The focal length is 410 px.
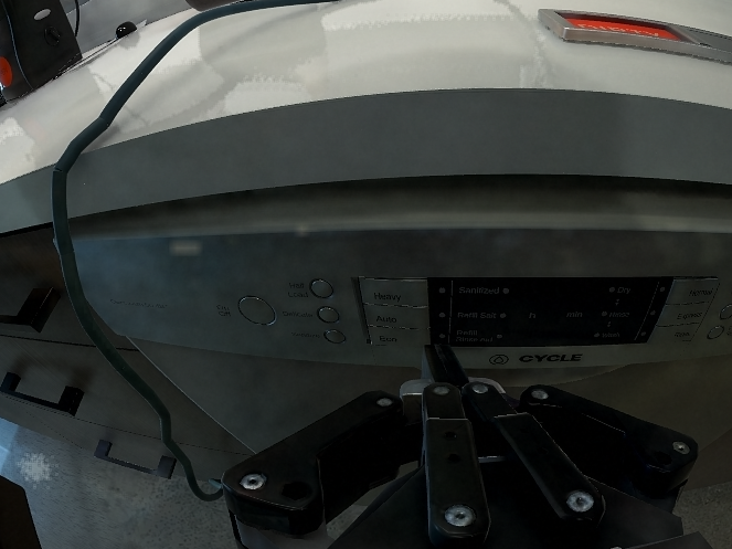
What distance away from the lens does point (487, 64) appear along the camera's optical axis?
0.498 feet

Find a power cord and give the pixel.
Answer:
(189, 475)

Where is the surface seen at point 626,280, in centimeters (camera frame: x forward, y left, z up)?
(16.4, -11.9, -0.2)

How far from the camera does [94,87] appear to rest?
295 millimetres

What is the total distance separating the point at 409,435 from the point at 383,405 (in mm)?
13

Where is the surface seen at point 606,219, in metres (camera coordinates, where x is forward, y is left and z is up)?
(0.153, -0.101, 0.024)

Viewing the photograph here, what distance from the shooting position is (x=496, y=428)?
97 mm

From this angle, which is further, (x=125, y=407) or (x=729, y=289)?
(x=125, y=407)

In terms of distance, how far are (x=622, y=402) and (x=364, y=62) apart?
28.8 centimetres

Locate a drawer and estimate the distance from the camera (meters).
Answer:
(103, 440), 0.731 meters

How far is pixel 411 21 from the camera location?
0.22m

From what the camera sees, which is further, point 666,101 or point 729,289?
point 729,289

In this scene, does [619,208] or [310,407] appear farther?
[310,407]

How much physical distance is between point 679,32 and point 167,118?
0.949ft

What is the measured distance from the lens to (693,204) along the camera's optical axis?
0.493 ft

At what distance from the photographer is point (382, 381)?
0.26 meters

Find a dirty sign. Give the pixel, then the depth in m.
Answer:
(629, 33), 0.158 m

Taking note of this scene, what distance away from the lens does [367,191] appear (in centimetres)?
18.5

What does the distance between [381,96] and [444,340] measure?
0.12 meters

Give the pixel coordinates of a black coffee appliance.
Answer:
(20, 31)

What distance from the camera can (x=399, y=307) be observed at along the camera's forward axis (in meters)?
0.19
